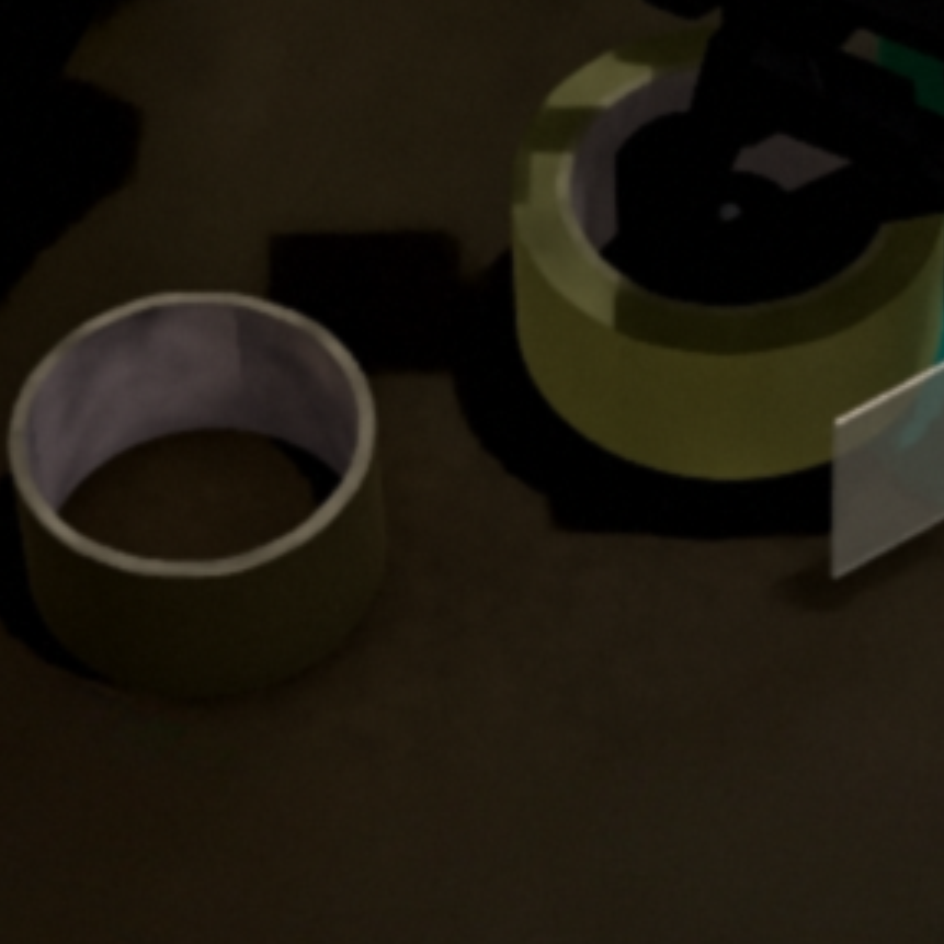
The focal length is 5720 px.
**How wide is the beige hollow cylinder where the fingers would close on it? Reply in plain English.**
0.08 meters

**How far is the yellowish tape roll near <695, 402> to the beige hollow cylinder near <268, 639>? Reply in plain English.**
About 0.11 meters.

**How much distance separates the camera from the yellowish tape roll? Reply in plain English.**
I'd estimate 1.31 meters.

